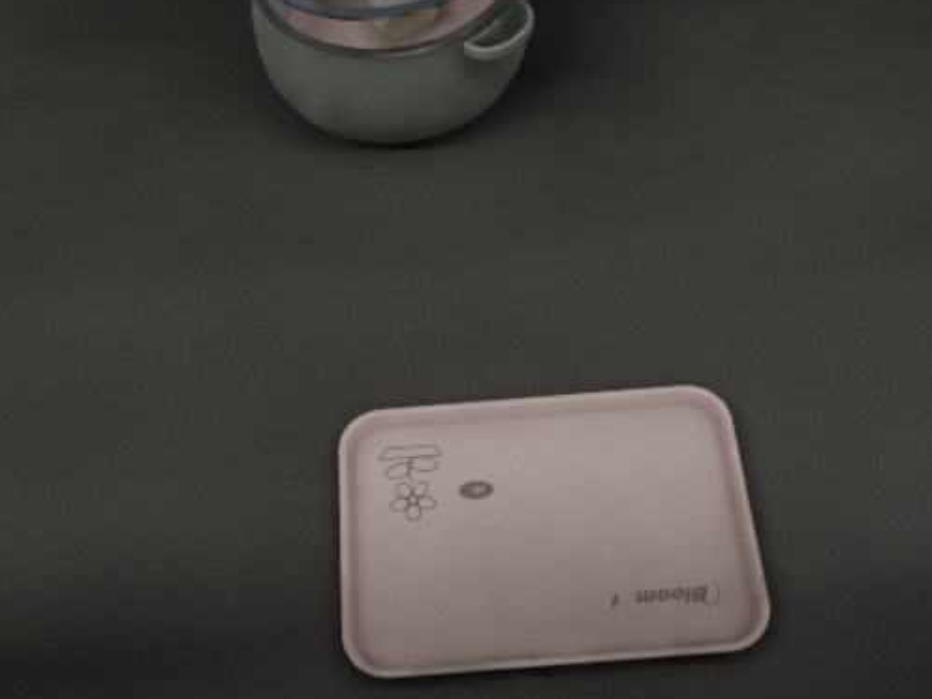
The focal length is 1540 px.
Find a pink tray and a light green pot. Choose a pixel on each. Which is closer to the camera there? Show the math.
Pink tray: at (579, 506), depth ≈ 116.8 cm
Light green pot: at (316, 89), depth ≈ 134.6 cm
Comparison: 116.8 < 134.6
Closer: pink tray
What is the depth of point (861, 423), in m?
1.201
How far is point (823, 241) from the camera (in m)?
1.314
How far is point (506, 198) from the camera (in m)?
1.365
